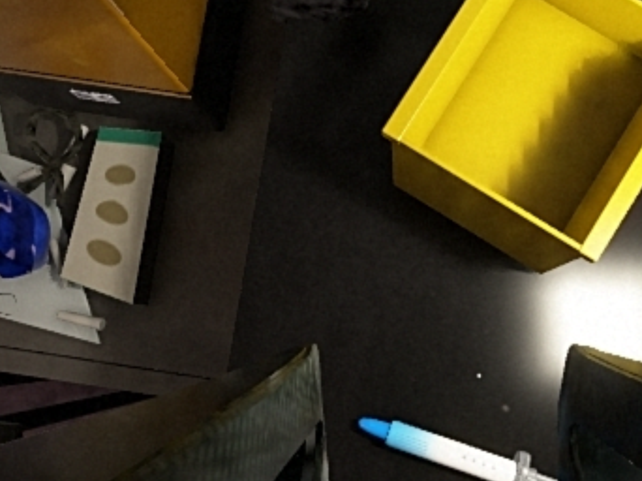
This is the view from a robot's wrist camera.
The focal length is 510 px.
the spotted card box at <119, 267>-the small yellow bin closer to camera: small yellow bin
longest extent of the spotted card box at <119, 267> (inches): 6
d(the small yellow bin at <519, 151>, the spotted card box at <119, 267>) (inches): 15
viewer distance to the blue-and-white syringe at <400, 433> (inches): 12
